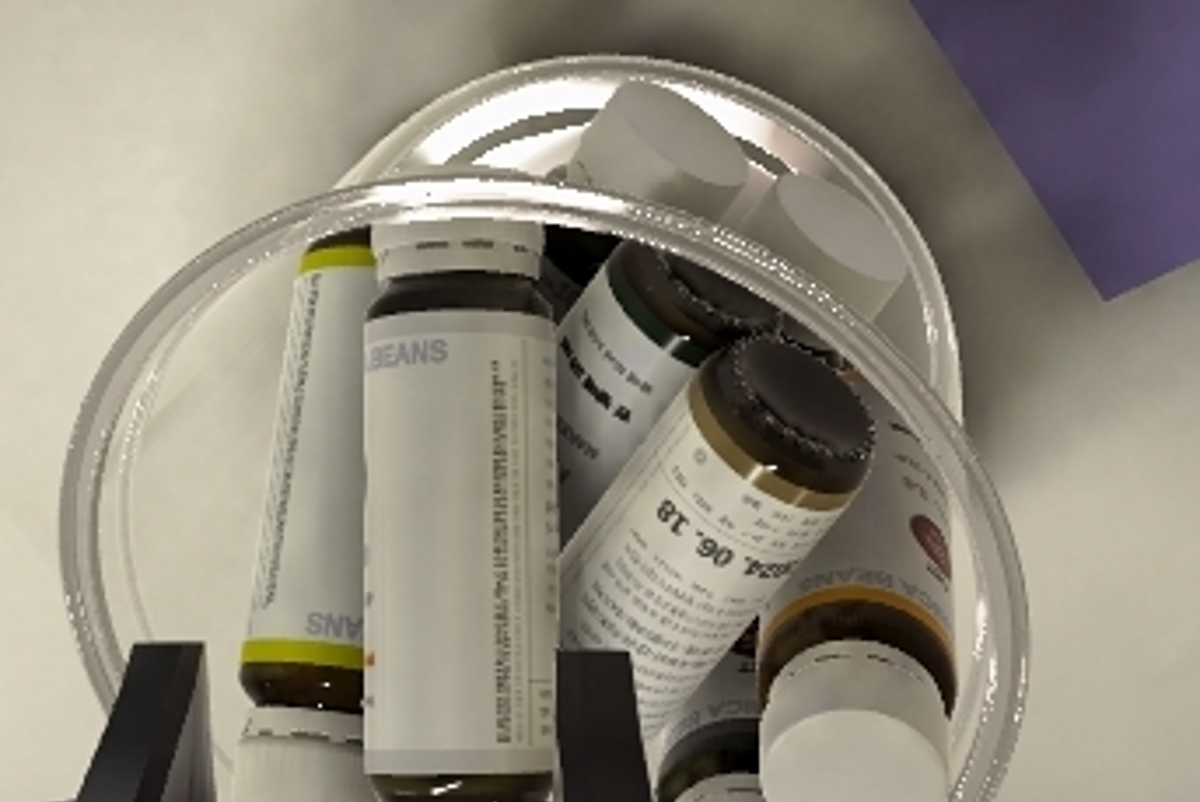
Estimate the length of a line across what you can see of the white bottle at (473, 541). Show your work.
Physical span: about 2.4 cm
Opposite edges: (364, 541), (559, 541)
Apparent span = 559 - 364 = 195 px
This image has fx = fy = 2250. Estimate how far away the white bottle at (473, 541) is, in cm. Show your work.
Depth = focal length * physical span / apparent span = 2250 * 2.4 / 195 = 27.7 cm
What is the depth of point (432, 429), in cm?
27.1
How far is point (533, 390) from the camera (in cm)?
27.6
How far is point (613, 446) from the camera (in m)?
0.284
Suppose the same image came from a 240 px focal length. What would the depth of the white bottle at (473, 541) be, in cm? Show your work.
Depth = focal length * physical span / apparent span = 240 * 2.4 / 195 = 3.0 cm
